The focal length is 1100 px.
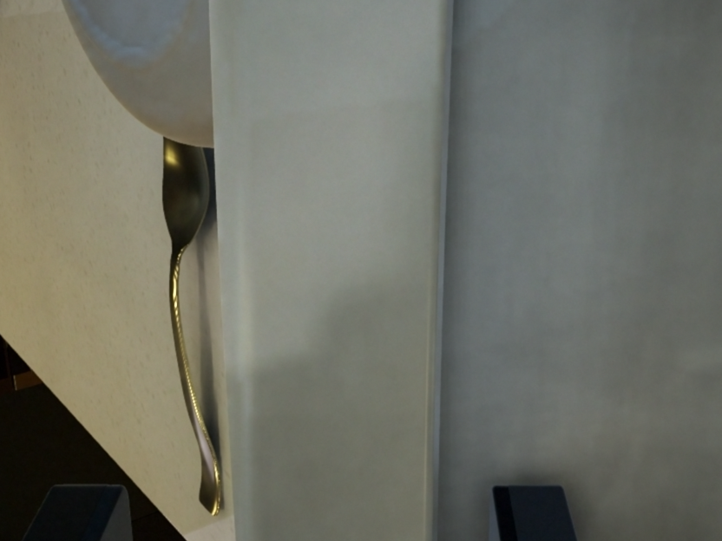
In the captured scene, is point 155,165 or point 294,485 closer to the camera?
point 294,485

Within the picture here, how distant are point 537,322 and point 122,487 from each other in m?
0.043

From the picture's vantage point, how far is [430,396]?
88mm

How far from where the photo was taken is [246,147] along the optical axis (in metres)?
0.094

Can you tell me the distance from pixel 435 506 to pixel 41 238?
594 millimetres

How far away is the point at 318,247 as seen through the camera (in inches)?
3.60

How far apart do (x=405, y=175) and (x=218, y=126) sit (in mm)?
21

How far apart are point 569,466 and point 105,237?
480 mm

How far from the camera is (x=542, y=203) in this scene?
10.6 cm

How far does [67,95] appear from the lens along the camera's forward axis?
0.564m

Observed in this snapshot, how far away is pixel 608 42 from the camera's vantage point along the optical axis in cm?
9.7

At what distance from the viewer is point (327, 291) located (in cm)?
9.2

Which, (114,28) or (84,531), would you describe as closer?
(84,531)

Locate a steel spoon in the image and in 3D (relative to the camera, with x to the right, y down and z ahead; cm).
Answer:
[180, 163], at (-7.5, -4.5, 46.5)

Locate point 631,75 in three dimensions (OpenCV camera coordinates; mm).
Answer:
(24, -17, 97)

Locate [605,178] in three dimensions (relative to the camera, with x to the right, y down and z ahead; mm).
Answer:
(23, -9, 101)

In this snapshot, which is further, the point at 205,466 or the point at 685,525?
the point at 205,466

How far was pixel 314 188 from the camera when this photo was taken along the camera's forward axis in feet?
0.295
